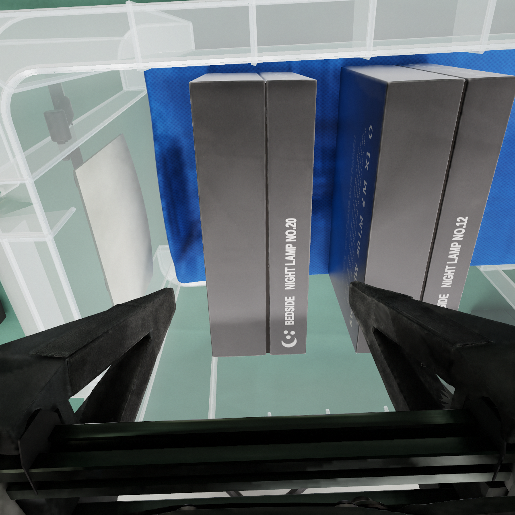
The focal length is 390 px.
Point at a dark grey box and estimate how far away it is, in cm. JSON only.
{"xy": [242, 98], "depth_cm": 15.7}
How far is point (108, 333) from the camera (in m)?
0.109
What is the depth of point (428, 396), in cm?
12.4
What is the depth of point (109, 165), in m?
0.174
